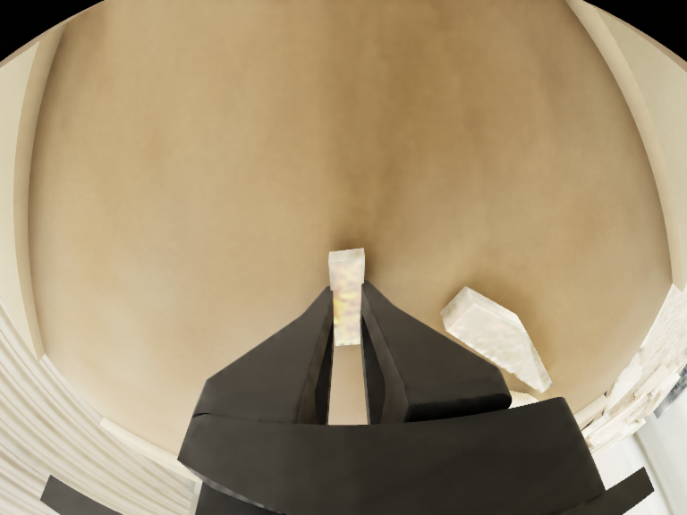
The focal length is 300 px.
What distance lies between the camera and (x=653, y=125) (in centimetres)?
6.9

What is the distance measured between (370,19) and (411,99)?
0.102 ft

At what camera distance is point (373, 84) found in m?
0.087

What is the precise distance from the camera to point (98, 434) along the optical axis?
0.900m

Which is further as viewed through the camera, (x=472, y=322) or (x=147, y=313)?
(x=147, y=313)

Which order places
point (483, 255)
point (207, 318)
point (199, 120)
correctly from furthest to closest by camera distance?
point (207, 318) > point (483, 255) > point (199, 120)

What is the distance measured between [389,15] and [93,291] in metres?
0.205

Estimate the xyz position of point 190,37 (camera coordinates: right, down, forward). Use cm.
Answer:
(-5.4, -7.8, 7.5)

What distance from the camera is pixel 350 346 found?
15.0 cm

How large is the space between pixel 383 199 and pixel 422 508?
9.7 centimetres

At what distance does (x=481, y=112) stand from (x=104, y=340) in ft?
0.849

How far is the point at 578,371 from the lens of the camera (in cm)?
17.5

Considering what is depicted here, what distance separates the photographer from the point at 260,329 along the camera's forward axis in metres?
0.145

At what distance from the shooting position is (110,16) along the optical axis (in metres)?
0.064

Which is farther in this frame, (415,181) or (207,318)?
(207,318)

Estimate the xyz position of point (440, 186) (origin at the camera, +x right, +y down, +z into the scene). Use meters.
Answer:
(0.036, -0.027, 0.105)

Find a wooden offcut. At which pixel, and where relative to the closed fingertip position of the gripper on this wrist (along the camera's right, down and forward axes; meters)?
(503, 326), offset (0.074, 0.017, 0.004)

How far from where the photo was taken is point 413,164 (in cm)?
10.1
